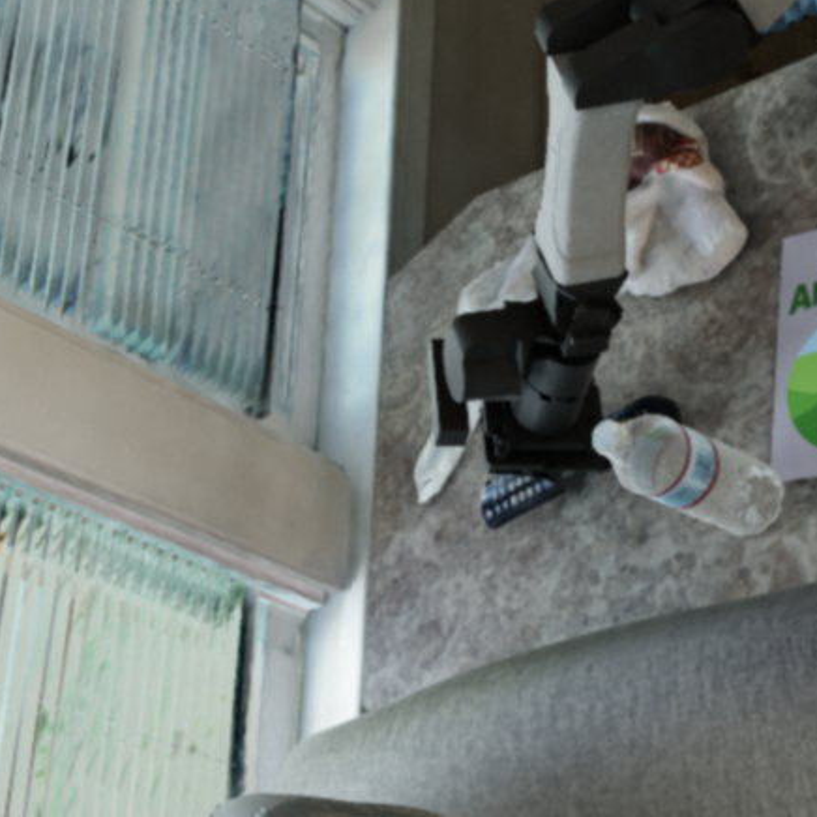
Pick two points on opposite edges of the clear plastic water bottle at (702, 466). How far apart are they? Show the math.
Real size ≈ 6.3 cm
Edges: (683, 513), (714, 440)
Size in the image = √((714 − 683)² + (513 − 440)²) = 79 px
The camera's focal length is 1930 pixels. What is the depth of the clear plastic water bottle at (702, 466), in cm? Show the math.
Distance from the camera = focal length × real size ÷ size in the image = 1930 × 6.3 ÷ 79 = 153.9 cm
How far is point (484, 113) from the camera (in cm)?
245.5
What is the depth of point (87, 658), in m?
1.762
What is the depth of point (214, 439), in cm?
189.7
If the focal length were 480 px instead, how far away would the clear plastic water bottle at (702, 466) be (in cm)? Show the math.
Distance from the camera = focal length × real size ÷ size in the image = 480 × 6.3 ÷ 79 = 38.3 cm
